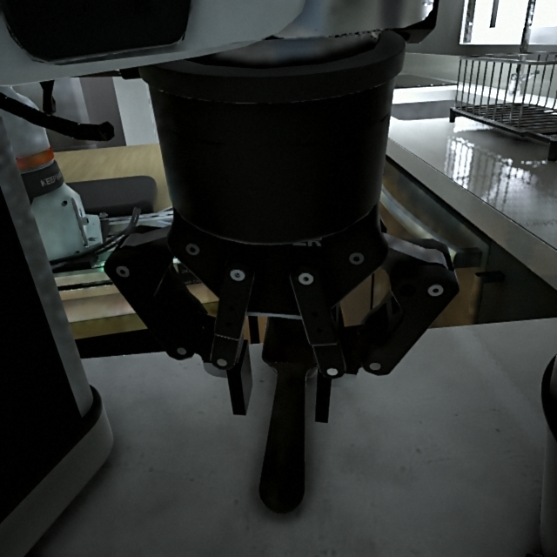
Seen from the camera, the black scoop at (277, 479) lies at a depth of 240 mm.
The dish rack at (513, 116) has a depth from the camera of 1018 mm.
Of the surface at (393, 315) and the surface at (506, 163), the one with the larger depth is the surface at (506, 163).
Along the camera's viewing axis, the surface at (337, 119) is 114 mm out.
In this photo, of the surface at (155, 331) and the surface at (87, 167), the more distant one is the surface at (87, 167).
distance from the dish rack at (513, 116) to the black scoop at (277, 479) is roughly 1056 mm
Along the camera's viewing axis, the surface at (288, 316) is 187 mm out.
